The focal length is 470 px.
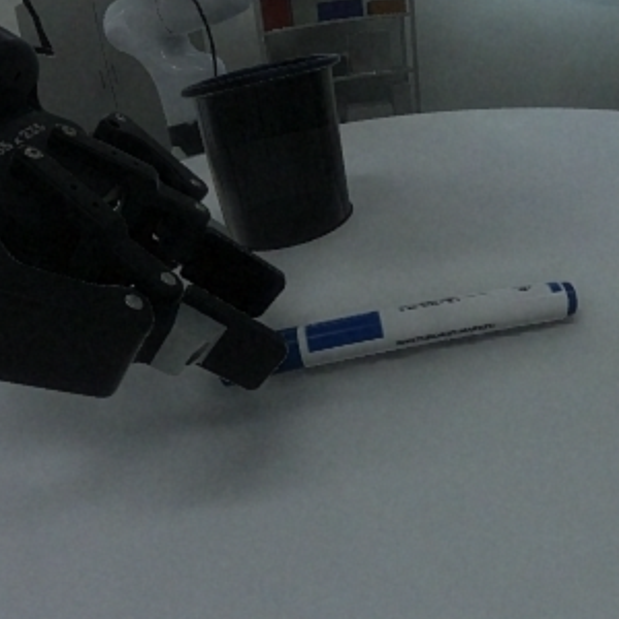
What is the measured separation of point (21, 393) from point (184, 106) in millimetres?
571

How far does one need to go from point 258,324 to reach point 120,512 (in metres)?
0.080

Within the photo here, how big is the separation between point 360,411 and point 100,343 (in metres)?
0.088

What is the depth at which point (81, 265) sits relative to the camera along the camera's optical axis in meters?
0.121

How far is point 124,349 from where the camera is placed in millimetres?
106

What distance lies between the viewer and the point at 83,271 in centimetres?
12.2

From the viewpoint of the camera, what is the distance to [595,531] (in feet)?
0.314

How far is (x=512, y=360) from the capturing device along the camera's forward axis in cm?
15.7

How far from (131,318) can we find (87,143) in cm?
7.5

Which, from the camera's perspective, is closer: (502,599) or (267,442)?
(502,599)

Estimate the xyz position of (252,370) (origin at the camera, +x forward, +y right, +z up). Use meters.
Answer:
(0.147, -0.018, -0.019)

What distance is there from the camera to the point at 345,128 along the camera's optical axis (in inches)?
19.82

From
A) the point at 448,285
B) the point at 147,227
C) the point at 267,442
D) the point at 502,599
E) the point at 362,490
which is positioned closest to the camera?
the point at 502,599

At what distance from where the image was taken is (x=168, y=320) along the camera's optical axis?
12.1cm

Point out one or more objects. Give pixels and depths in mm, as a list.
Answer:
- pen holder (296, 143): 239 mm

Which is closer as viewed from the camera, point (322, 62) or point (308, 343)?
point (308, 343)

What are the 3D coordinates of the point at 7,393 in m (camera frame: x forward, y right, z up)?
(0.226, -0.174, -0.036)

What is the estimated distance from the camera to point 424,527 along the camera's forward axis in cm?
11.3
